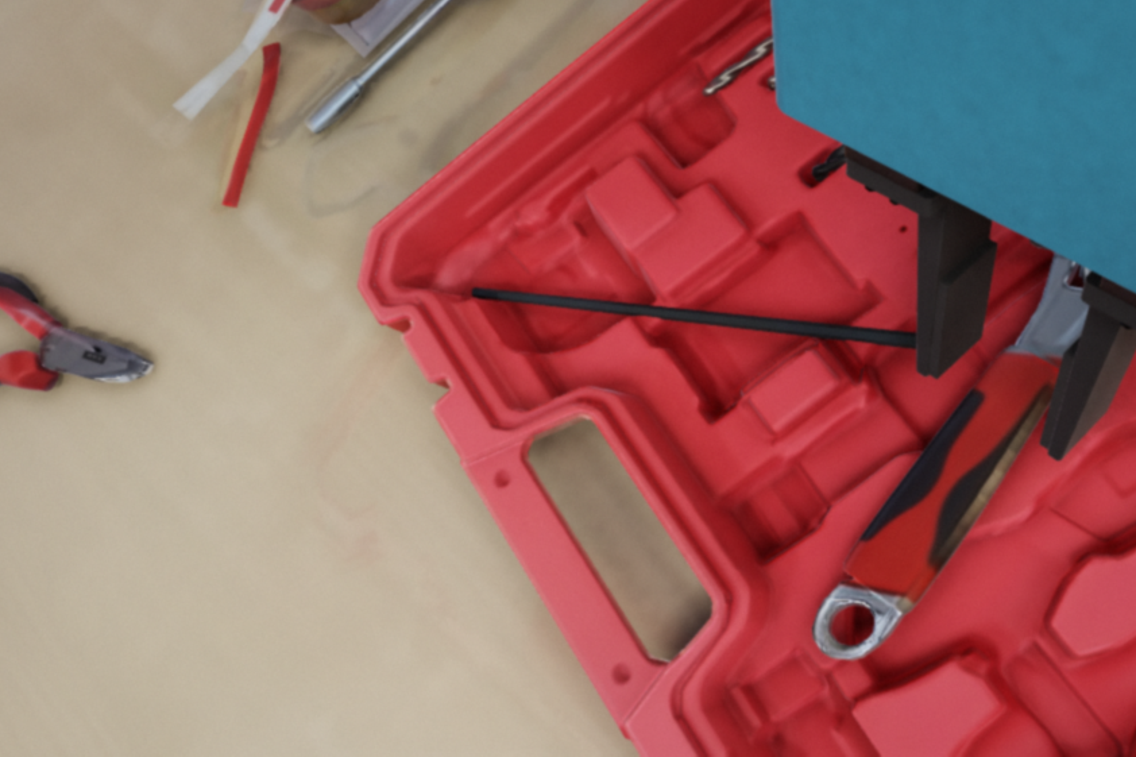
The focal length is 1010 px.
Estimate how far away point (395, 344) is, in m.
0.43
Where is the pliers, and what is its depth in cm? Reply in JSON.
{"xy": [116, 360], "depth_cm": 46.2}
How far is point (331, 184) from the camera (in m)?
0.46
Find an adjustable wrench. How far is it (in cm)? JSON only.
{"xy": [891, 572], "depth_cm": 30.8}
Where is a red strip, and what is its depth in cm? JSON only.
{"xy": [269, 57], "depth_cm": 48.2}
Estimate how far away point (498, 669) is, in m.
0.38
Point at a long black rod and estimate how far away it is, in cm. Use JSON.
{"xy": [690, 315], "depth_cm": 36.4}
